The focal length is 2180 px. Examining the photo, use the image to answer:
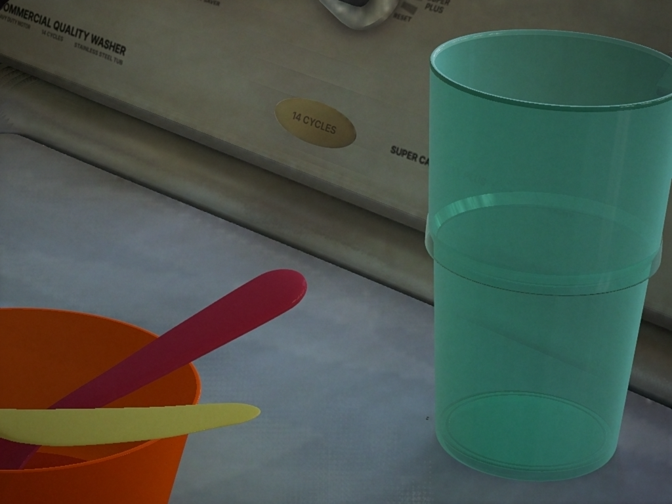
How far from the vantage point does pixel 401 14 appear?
3.065 feet

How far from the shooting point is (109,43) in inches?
41.08

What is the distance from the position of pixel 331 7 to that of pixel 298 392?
0.209 m

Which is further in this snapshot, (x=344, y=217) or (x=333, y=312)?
(x=344, y=217)

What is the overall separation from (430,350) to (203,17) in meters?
0.241

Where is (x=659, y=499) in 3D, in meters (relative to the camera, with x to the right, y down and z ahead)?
(0.110, 0.084, 0.739)

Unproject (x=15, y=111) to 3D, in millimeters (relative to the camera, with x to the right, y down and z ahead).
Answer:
(-157, -69, 1066)

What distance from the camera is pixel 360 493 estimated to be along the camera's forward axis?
0.735 meters

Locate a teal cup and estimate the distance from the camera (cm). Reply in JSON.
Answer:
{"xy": [524, 369], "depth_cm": 72.7}

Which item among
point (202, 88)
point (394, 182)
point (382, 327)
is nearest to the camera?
point (382, 327)

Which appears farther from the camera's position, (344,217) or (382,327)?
(344,217)

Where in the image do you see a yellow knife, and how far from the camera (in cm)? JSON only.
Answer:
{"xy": [86, 422], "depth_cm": 66.0}

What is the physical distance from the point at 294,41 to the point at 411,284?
0.454 feet

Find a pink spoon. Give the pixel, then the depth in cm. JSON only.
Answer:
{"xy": [242, 308], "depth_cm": 71.2}

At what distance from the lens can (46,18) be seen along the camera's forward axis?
3.527ft

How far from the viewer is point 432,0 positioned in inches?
36.46

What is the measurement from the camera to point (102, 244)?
3.044 feet

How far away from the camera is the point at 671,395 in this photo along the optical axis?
2.657ft

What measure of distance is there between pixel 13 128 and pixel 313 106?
0.180 meters

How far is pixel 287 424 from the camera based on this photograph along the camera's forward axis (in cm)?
78.1
